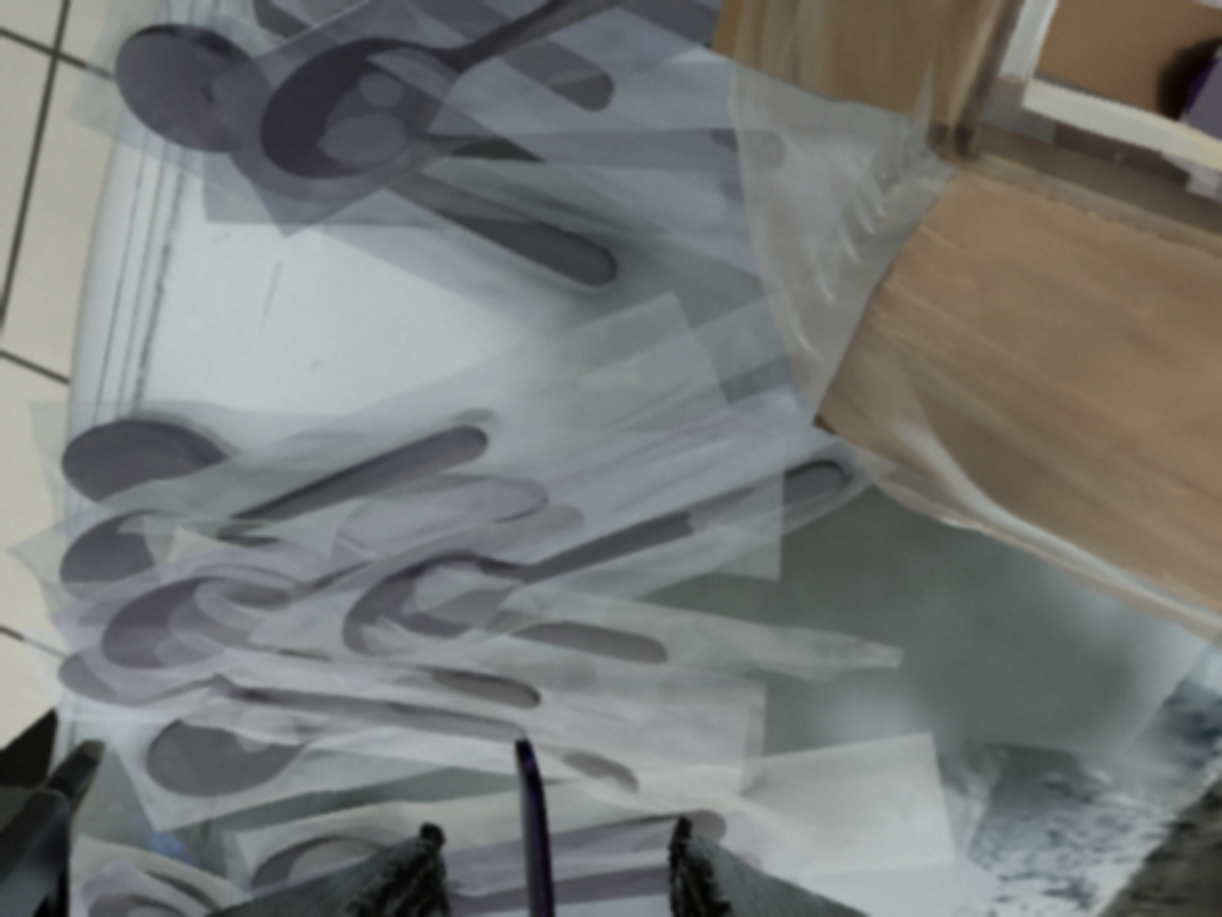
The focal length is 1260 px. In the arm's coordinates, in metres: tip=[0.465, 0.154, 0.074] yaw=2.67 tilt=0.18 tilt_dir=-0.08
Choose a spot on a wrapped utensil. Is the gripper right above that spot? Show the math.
Wrapped utensil: at (905, 796)
Going straight down, the gripper lands at: (680, 523)
Gap right in the image ≈ 0.068 m
Gap up in the image ≈ -0.087 m
Image right, in the arm's axes = (cos(yaw), sin(yaw)) = (cos(2.67), sin(2.67)) = (-0.891, 0.454)
Image up, in the arm's axes = (-sin(yaw), cos(yaw)) = (-0.454, -0.891)
Move = gap right · image right + gap up · image up = 0.068 · (-0.891, 0.454) + (-0.087) · (-0.454, -0.891) = (-0.021, 0.108) m
Target = tip + move = (0.465, 0.154) + (-0.021, 0.108) = (0.444, 0.262) m
Distance to move = √((-0.021)² + 0.108²) = 0.110 m
Lined up (within 0.02 m)? 0.110 ≥ 0.02, so no
